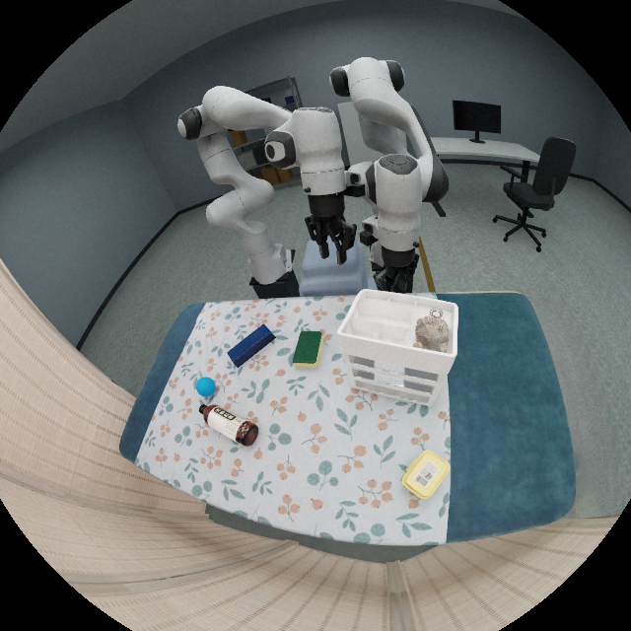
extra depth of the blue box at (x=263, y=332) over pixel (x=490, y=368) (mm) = 226
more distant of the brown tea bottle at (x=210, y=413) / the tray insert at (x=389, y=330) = brown tea bottle
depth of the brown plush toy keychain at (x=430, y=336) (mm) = 420
